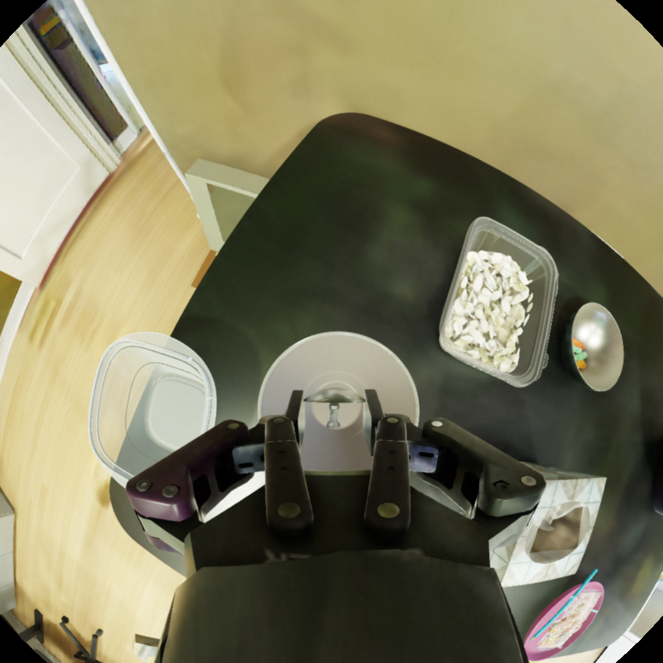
what move, relative to the hand itself, reaches the clear container at <538, 272>
(Unit: centimeters) Answer: Right: 27.6 cm, up: 8.6 cm, forward: 18.5 cm.
By how much should the gripper move forward to bring its tips level with the small shiny bowl at <600, 370>, in centimeters? Answer: 14.4 cm.
Looking at the gripper, is the small shiny bowl at <600, 370> off to its left or its right? Answer: Right.
